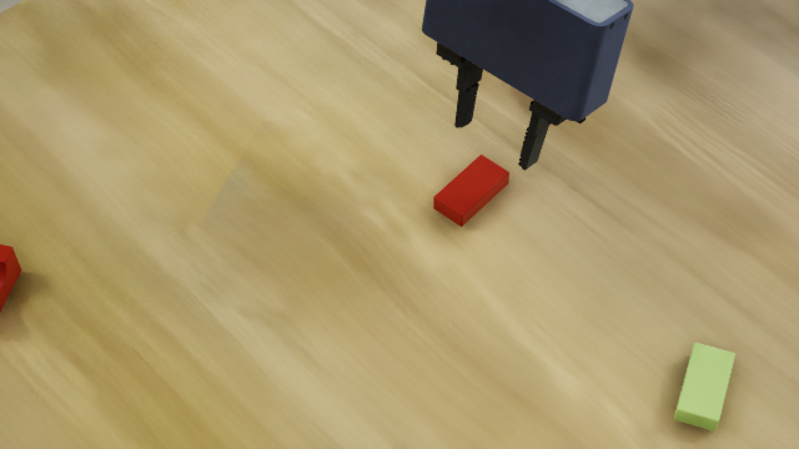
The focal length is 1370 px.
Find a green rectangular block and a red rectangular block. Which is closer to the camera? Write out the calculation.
Green rectangular block: at (714, 363), depth ~ 97.8 cm
Red rectangular block: at (465, 197), depth ~ 107.6 cm
Compare the depths: 97.8 < 107.6
Closer: green rectangular block
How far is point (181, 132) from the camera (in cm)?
114.4
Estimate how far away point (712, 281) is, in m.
1.041
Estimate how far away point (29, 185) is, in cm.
111.2
